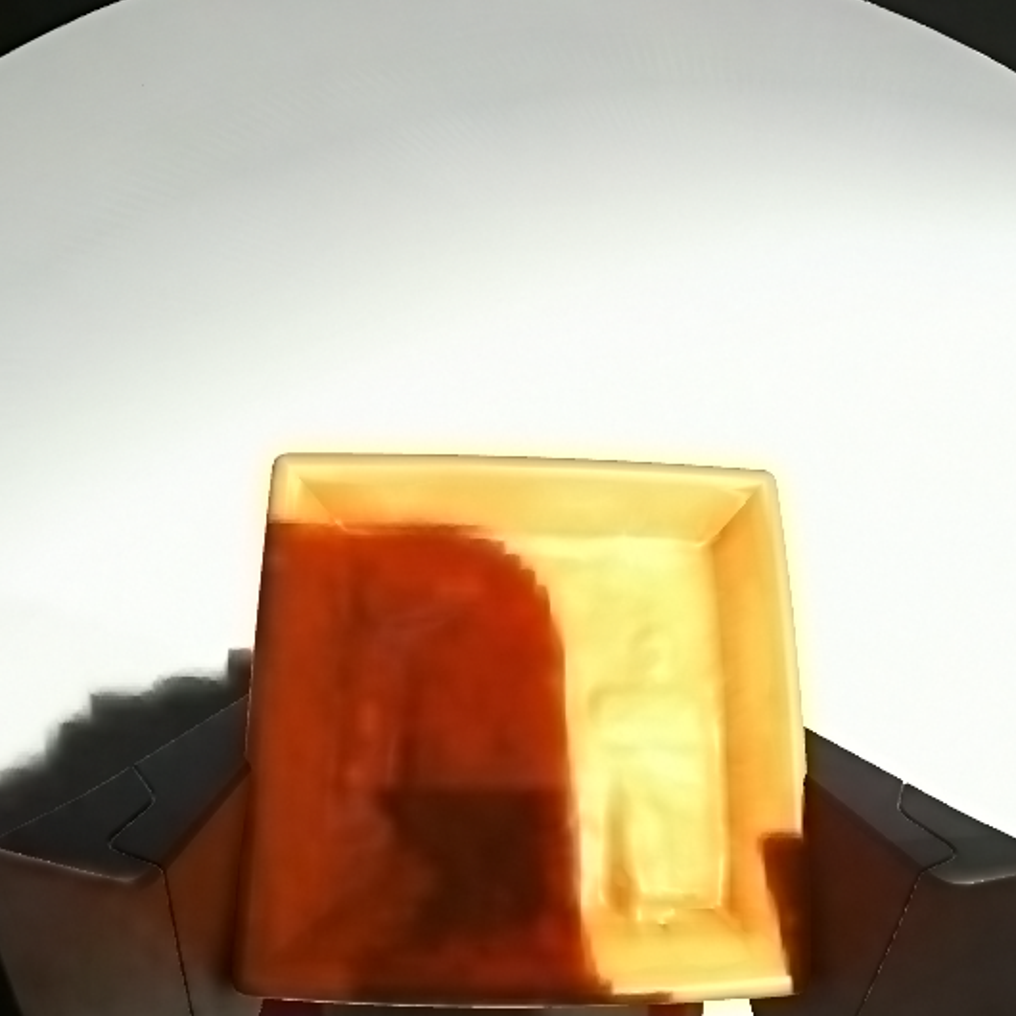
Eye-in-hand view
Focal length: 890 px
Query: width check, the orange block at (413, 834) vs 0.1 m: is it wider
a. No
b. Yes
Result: a. No
